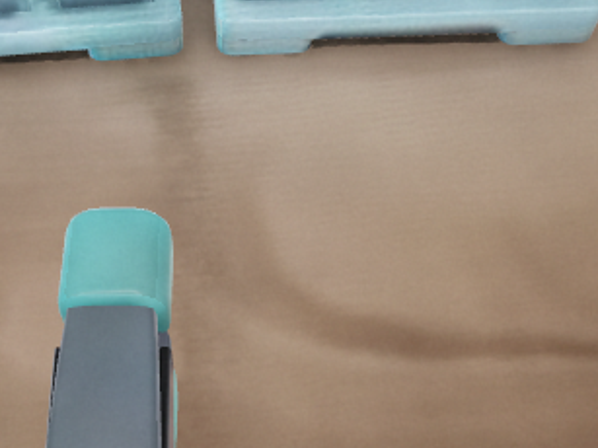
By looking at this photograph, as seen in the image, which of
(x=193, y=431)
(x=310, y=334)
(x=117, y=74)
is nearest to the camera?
(x=193, y=431)

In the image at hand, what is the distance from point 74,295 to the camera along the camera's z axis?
3.35 inches

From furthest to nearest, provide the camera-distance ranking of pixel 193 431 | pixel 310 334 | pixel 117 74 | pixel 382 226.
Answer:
1. pixel 117 74
2. pixel 382 226
3. pixel 310 334
4. pixel 193 431

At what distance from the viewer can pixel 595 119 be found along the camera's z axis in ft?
1.302

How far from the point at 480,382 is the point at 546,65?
0.634ft

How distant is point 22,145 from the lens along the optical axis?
35.7 centimetres

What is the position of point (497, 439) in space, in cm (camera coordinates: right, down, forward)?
(7.2, 7.9, 29.0)

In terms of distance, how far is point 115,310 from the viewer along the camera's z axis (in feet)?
0.280

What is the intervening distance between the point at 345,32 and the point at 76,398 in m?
0.346

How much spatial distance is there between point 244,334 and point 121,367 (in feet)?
0.742

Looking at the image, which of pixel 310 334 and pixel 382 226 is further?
pixel 382 226

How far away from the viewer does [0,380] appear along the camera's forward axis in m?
0.284

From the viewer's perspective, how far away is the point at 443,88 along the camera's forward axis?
40.3 centimetres

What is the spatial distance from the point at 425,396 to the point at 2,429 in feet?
0.522

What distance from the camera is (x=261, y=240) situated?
1.100 ft

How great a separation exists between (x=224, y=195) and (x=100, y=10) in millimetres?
122

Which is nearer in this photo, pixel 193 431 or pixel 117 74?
pixel 193 431

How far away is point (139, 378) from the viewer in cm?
8.2

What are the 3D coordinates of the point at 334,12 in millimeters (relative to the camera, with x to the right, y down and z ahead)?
(17, -106, 397)

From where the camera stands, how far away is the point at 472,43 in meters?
0.426

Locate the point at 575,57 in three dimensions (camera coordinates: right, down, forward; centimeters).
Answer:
(14.3, -8.7, 42.5)

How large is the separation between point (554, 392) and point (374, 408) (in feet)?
0.228
